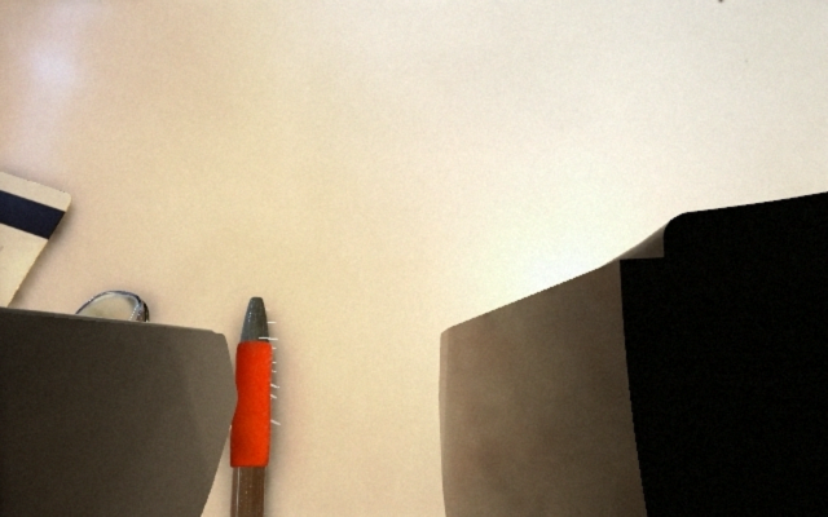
Operator: Is the pen near column 254, row 432 inside 23 cm of the manipulator's finger tips? (Y/N)
Robot: Y
Operator: How far must I push the gripper forward so the fingertips line up with the spot at pixel column 479, row 270 in centimeters? Round it. Just the number.
Robot: 12
Operator: Looking at this frame, how far are the fingertips from the spot at pixel column 512, row 45 in centimeters? Round it. Just the number.
Robot: 19
Operator: Compute the distance between the fingertips and the spot at pixel column 76, row 78. Measure in centimeters. Round it. Just the number.
Robot: 24
Operator: Check: the spot at pixel column 479, row 270 lies to the left of the end effector? (Y/N)
Robot: N
